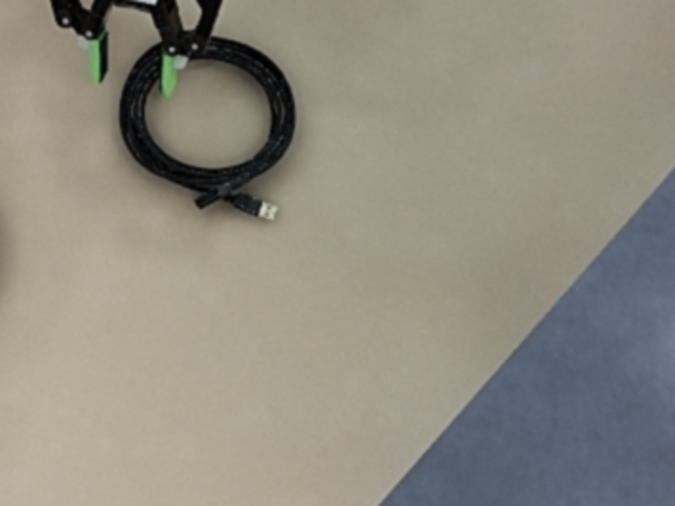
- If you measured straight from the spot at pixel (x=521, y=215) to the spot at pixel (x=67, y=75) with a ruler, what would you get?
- 41.9 cm
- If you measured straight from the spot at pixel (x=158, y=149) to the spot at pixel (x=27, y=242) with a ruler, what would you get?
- 13.1 cm
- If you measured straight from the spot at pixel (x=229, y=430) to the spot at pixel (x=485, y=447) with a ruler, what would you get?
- 100.0 cm
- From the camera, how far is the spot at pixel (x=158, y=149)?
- 65.5 cm
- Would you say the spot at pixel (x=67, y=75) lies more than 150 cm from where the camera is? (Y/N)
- N
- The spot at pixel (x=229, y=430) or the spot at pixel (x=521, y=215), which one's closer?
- The spot at pixel (x=229, y=430)
